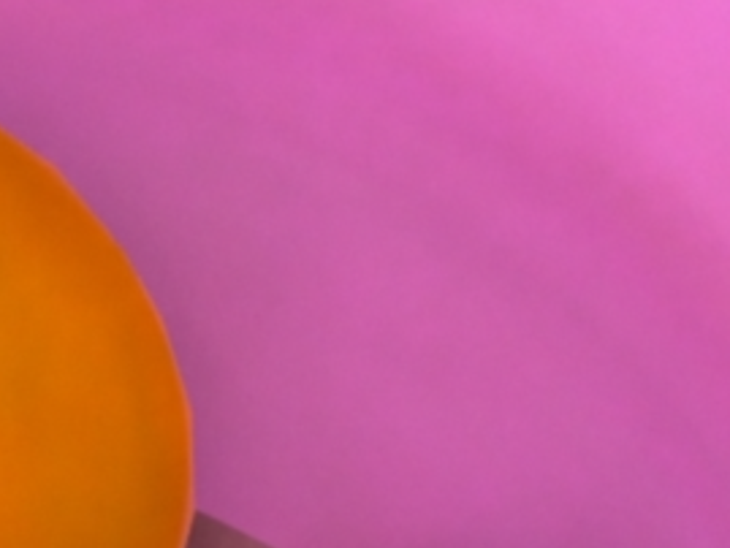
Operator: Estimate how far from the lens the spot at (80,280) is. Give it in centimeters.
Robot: around 8.0 cm
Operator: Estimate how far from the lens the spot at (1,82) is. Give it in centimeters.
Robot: around 12.1 cm
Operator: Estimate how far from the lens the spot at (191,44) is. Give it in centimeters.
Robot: around 12.4 cm
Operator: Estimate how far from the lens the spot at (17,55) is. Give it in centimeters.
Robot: around 12.2 cm
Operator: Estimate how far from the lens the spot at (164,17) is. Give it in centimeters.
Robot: around 12.3 cm
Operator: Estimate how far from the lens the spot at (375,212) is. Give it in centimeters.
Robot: around 12.8 cm
